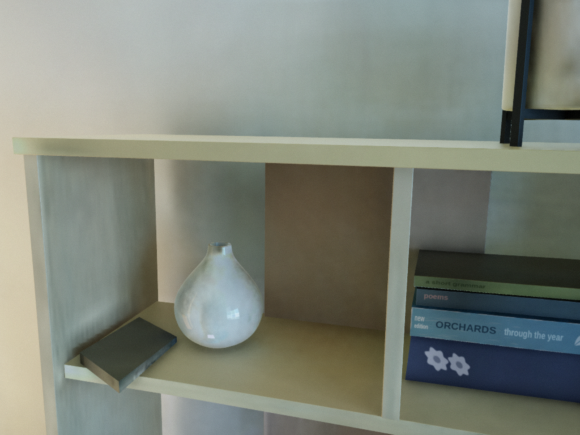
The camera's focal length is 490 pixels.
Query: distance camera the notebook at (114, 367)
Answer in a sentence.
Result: Looking through the camera, the notebook at (114, 367) is about 54.5cm away.
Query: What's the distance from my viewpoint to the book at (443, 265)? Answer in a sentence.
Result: Along the camera's viewing axis, the book at (443, 265) is 57.3cm out.
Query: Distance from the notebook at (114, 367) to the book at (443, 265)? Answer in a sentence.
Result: In the real scene, the book at (443, 265) and the notebook at (114, 367) are separated by 39.6cm, point to point.
